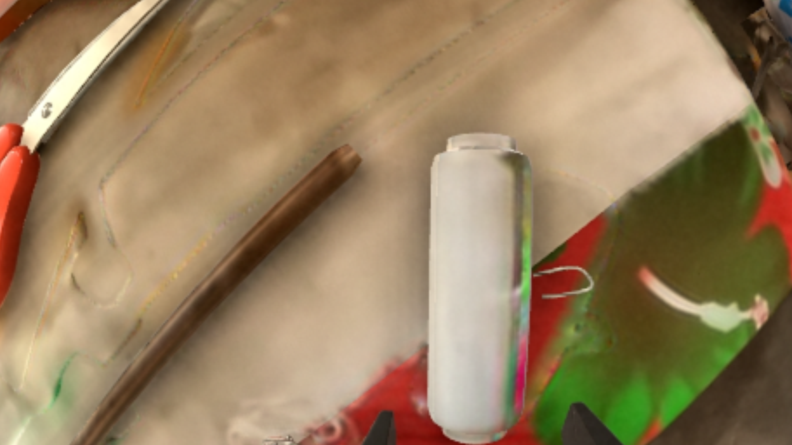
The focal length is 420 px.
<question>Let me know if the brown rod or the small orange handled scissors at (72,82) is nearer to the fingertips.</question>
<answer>The brown rod, it's closer.</answer>
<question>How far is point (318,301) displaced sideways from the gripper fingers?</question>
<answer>That's 45mm left.</answer>
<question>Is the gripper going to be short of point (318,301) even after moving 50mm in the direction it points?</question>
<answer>No</answer>
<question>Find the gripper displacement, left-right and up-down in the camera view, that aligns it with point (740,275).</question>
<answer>Shift 104mm right and 17mm up.</answer>
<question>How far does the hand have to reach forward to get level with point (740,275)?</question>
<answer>41mm forward.</answer>
